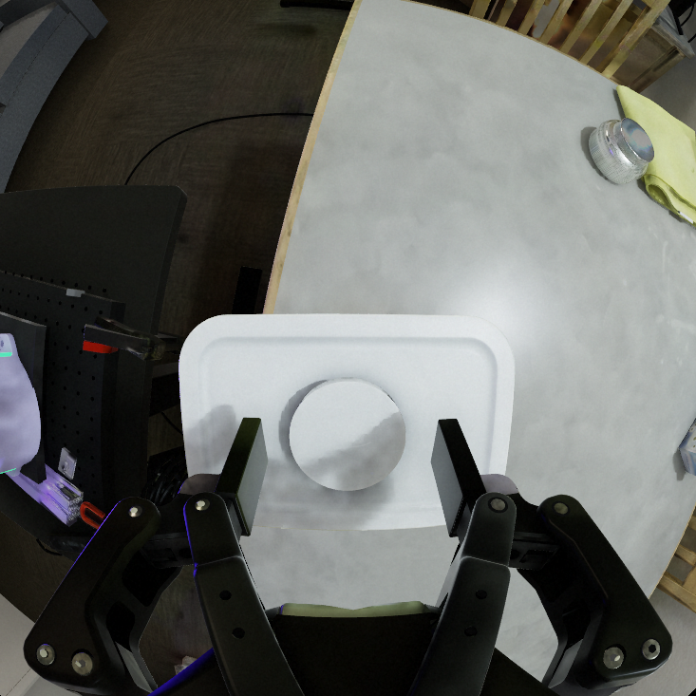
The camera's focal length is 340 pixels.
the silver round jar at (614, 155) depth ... 26.4 cm
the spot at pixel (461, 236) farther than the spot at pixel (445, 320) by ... 15.9 cm
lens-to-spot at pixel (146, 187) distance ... 32.2 cm
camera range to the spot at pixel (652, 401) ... 31.7 cm
